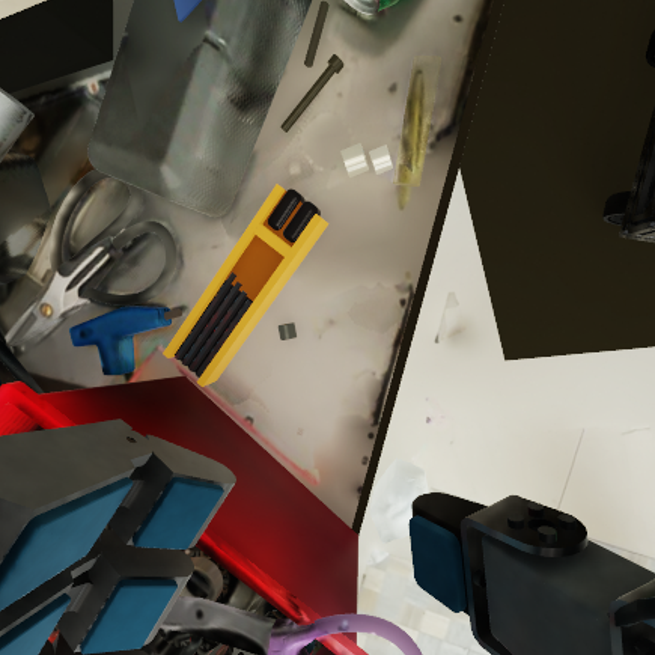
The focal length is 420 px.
[request] In this image, is the grey case seen at (207, 67) over 100 mm away from the camera? (yes/no)
[reply] yes
[request] Looking at this photo, what's the depth of the grey handled scissors seen at (59, 294)? In mm, please.
[reply] About 336 mm from the camera.
[request] Roughly how far is the long silver-grey bar seen at (3, 119) from the grey handled scissors seen at (59, 294) in the actual scene? In mm, please.
[reply] About 138 mm apart.
[request] I'd like the distance from the camera to the purple handled scissors seen at (277, 634). In mm, please.
[reply] Somewhere near 194 mm.
[request] Quick one: depth of the spot at pixel (104, 12)? In mm, please.
[reply] 311 mm or so.
[request] Looking at this photo, what's the depth of the spot at pixel (297, 524)? In mm, please.
[reply] About 260 mm from the camera.
[request] For this image, determine the depth of the long silver-grey bar seen at (3, 119). In mm, please.
[reply] The long silver-grey bar seen at (3, 119) sits about 235 mm away.
[request] Give the depth of the spot at pixel (625, 604) relative to the camera. In mm, please.
[reply] I'd say 68 mm.
